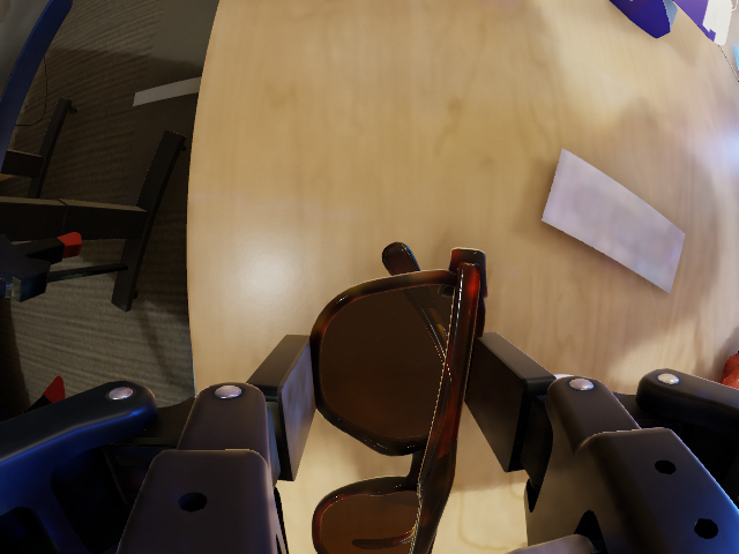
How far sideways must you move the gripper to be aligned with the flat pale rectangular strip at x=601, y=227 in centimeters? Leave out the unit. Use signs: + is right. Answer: 9.8
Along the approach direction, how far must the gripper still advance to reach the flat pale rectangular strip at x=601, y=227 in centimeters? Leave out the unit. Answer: 3.4
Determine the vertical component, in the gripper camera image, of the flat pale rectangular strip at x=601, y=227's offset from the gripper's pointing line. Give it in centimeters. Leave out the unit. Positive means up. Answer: 4.6
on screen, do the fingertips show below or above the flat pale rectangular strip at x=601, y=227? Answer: below
